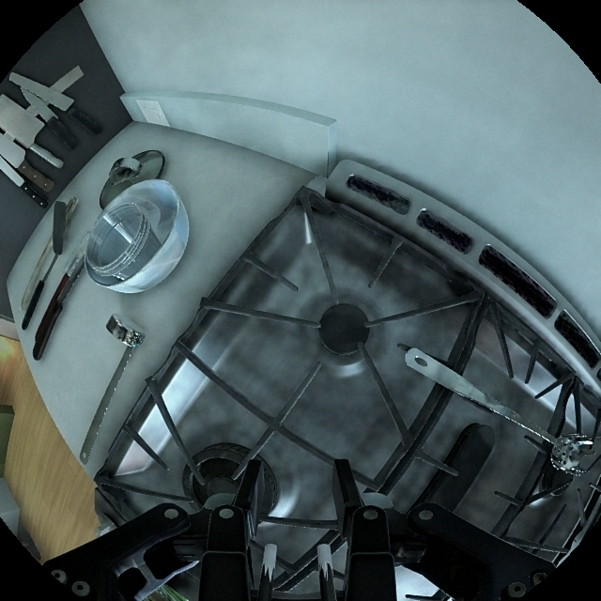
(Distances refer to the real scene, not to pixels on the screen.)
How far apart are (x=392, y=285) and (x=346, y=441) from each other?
214 millimetres

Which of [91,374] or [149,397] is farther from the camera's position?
[91,374]

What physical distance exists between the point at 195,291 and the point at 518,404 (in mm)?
512

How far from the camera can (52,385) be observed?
29.0 centimetres

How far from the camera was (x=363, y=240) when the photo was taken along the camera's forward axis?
0.32m

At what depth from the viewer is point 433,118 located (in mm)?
198

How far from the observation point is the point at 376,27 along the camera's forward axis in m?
0.14

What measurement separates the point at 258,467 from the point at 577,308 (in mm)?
458

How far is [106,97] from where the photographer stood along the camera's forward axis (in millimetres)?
392

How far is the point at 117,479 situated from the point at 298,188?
1.707 feet

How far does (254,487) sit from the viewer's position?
8.2 centimetres

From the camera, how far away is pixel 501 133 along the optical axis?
0.16 meters

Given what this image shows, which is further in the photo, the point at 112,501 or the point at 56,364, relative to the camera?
the point at 56,364

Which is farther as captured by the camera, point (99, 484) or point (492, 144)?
point (99, 484)

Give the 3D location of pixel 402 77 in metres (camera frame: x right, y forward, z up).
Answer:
(0.104, 0.175, 0.228)

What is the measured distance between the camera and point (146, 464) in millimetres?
273

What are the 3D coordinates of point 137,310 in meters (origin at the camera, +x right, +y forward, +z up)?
(-0.238, 0.321, -0.014)
